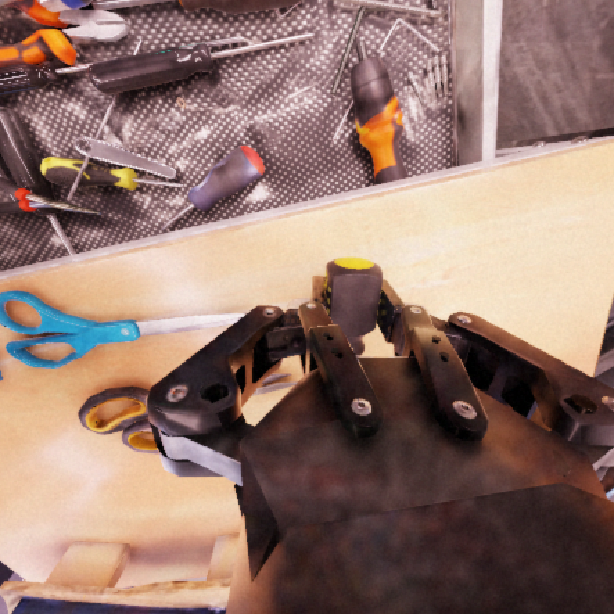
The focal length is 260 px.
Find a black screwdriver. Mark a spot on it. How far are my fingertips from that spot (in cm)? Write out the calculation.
Where the fingertips would meet: pixel (348, 293), depth ≈ 16.3 cm
Black screwdriver: pixel (180, 68), depth ≈ 22.5 cm
Forward = object depth − fingertip depth = 22.5 − 16.3 = 6.2 cm
Right of the fingertips ≈ -13.5 cm
Down from the fingertips ≈ -19.0 cm
Distance = √(forward² + right² + down²) = √(6.2² + (-13.5)² + (-19.0)²) = 24.1 cm
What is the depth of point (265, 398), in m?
0.239
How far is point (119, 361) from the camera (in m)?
0.221
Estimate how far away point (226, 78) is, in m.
0.247
